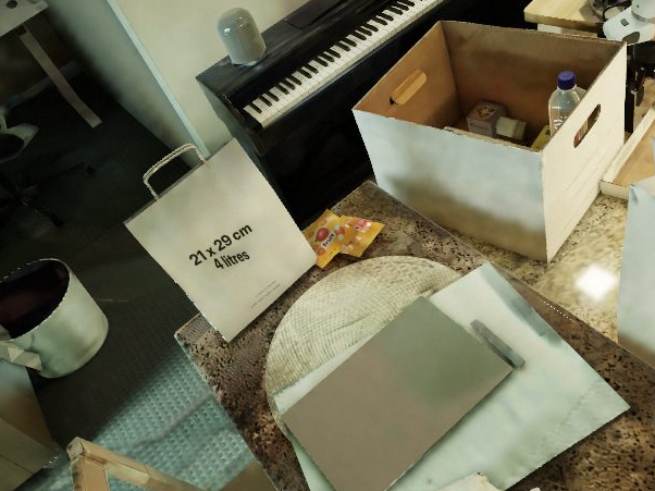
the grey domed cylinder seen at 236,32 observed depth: 196.8 cm
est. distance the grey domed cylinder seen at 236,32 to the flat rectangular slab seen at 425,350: 140.9 cm
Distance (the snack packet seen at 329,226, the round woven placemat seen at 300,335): 22.2 cm
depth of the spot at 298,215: 257.7 cm
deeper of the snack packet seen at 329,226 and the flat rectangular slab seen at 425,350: the snack packet
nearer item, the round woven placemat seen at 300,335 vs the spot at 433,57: the round woven placemat seen at 300,335
